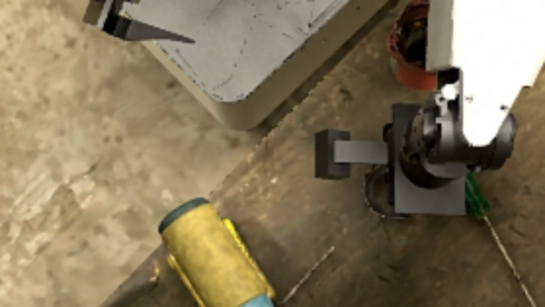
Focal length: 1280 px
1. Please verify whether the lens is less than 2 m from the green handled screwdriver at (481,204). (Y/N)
Y
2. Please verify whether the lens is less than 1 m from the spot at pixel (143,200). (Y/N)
N
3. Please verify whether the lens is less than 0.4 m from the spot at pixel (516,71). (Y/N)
N
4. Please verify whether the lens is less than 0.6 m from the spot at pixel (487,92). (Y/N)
N
